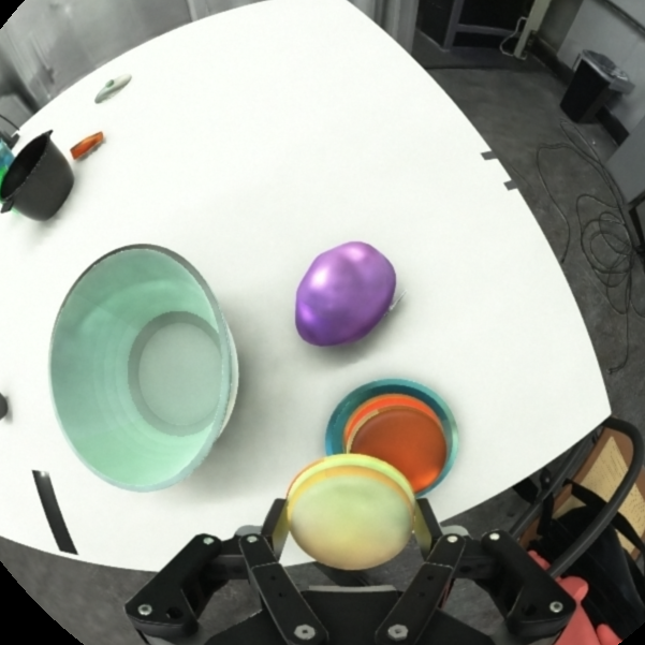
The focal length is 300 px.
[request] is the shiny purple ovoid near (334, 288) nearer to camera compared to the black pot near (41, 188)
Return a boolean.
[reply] true
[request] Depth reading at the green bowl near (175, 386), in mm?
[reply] Close to 237 mm.
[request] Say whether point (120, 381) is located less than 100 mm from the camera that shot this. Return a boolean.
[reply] false
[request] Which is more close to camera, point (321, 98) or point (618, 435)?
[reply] Point (321, 98) is closest.
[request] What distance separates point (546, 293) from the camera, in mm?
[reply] Point (546, 293) sits about 230 mm away.
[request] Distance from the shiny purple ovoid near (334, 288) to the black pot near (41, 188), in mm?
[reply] About 420 mm apart.
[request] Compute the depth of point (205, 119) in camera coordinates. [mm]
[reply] Roughly 309 mm from the viewpoint.
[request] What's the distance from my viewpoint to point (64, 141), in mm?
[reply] 349 mm.
